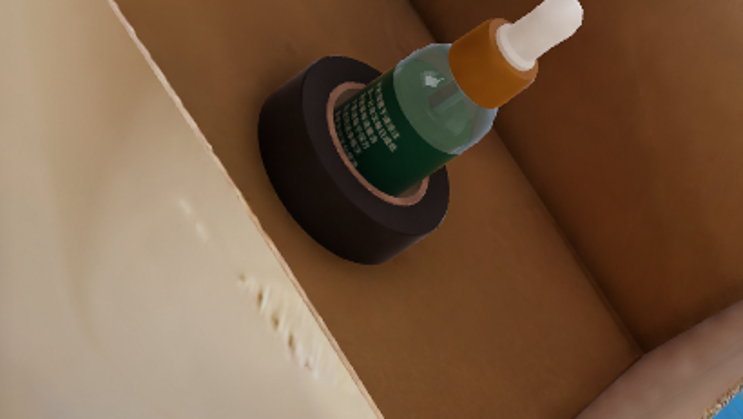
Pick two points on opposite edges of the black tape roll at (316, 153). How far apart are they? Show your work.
Real span ≈ 5.8 cm
Edges: (290, 78), (407, 248)
Apparent span = √((407 − 290)² + (248 − 78)²) = 206 px
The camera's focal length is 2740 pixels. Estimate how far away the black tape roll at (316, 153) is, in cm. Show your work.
Distance from the camera = focal length × real span / apparent span = 2740 × 5.8 / 206 = 77.1 cm
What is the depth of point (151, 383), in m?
0.588
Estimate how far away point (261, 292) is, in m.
0.573
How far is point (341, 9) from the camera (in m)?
0.840
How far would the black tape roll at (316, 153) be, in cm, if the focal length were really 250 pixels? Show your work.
Distance from the camera = focal length × real span / apparent span = 250 × 5.8 / 206 = 7.0 cm
